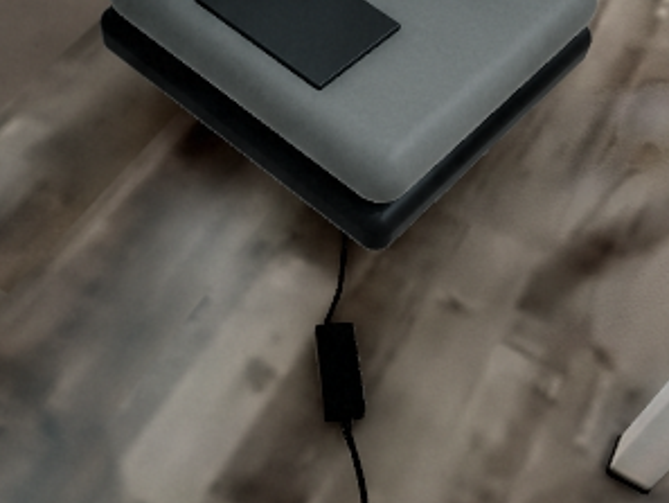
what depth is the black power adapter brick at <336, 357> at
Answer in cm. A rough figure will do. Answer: 104 cm from the camera.
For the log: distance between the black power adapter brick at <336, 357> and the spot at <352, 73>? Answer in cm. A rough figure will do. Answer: 32 cm or so.
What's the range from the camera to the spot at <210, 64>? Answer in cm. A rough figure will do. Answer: The camera is 107 cm from the spot at <210, 64>.
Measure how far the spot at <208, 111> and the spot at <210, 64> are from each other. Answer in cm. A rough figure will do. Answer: Straight line: 8 cm.
